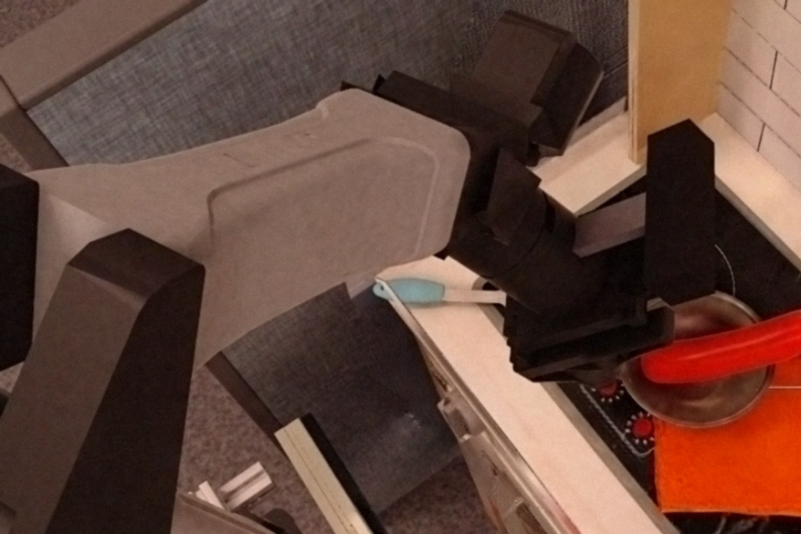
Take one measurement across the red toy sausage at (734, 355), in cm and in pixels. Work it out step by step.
Real span ≈ 2.6 cm
Opposite edges: (728, 331), (739, 372)
Span in the image = √((739 − 728)² + (372 − 331)²) = 42 px
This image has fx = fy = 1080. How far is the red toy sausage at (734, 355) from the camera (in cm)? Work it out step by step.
Depth = focal length × real span / span in the image = 1080 × 2.6 / 42 = 66.9 cm
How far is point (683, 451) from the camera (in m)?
0.693
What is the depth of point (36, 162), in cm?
62.5
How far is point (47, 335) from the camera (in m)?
0.276
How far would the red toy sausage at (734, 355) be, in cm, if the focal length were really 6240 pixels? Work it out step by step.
Depth = focal length × real span / span in the image = 6240 × 2.6 / 42 = 386.3 cm
